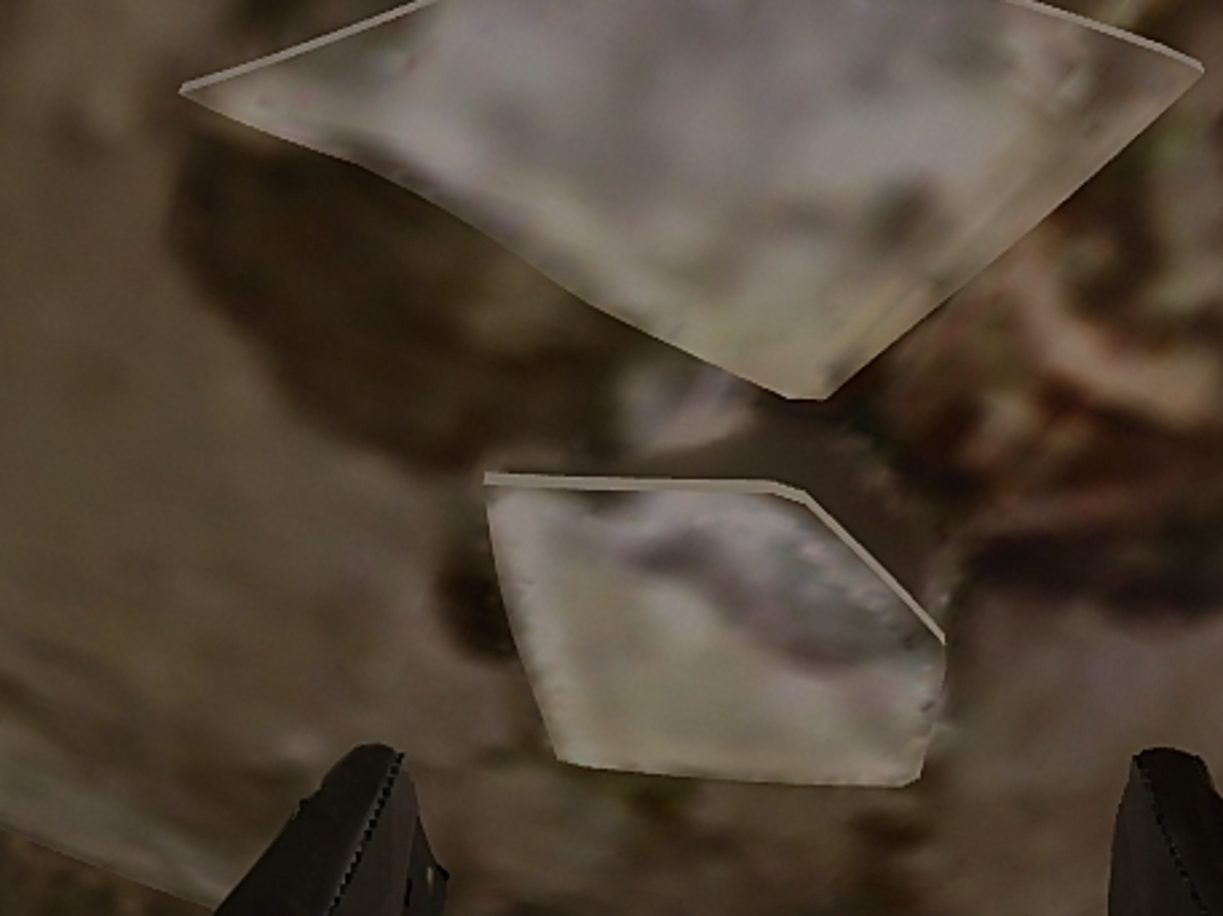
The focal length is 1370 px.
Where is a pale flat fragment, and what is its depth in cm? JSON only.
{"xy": [777, 625], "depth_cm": 10.5}
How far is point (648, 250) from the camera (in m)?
0.084
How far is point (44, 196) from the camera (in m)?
0.082
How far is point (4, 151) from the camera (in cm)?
8.0
